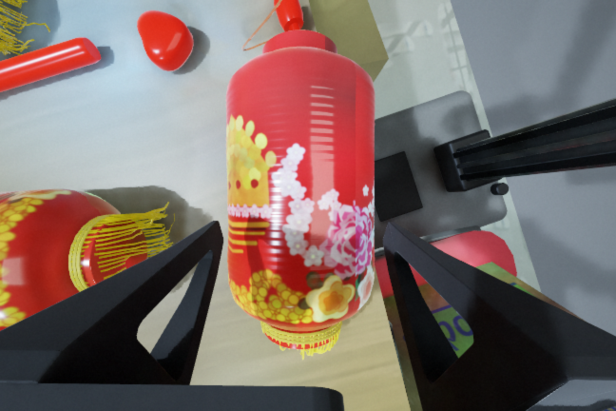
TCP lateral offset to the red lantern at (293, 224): 0.5 centimetres left
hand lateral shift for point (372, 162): 4.5 centimetres right
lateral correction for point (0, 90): 28.4 centimetres left
